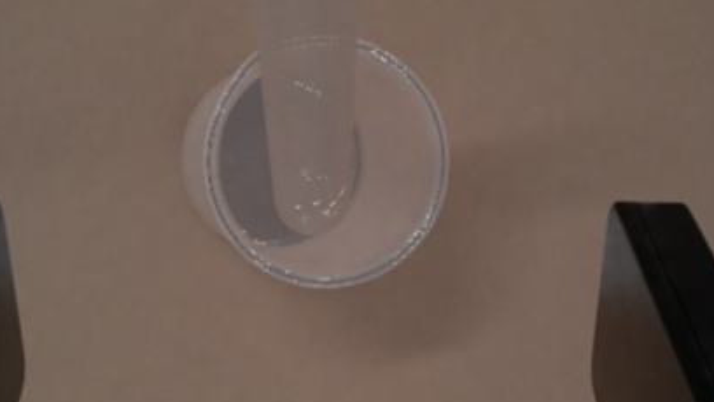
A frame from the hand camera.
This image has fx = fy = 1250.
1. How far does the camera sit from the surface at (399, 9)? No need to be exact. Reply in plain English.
The surface at (399, 9) is at a depth of 31 centimeters.
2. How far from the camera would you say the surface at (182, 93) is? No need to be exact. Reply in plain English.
The distance from the camera to the surface at (182, 93) comes out to 29 centimeters.
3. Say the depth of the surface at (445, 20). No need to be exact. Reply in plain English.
From the lens, the surface at (445, 20) is about 31 centimeters away.
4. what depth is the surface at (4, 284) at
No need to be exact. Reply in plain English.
The surface at (4, 284) lies at roughly 12 centimeters from the camera.
